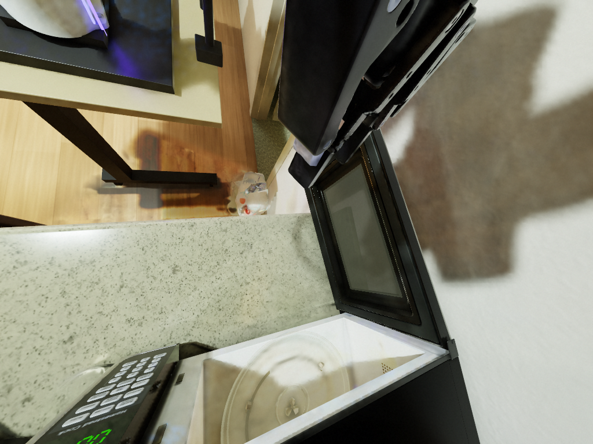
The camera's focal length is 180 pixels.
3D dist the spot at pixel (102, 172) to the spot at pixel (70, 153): 28.5 cm
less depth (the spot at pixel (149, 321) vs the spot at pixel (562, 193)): the spot at pixel (562, 193)
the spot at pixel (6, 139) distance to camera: 97.7 cm
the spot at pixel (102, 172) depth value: 101.5 cm
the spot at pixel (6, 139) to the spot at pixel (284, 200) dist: 156.8 cm
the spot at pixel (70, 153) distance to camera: 106.5 cm
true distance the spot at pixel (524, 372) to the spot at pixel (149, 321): 58.1 cm
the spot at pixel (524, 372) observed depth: 21.6 cm
